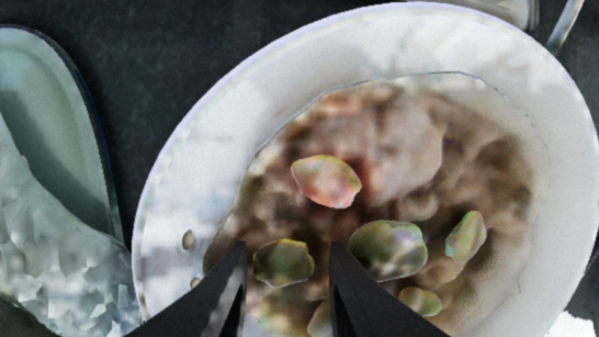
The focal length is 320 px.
<question>How close are the fingertips to the spot at (61, 183), distance-wise?</question>
<answer>Roughly 11.7 centimetres.</answer>
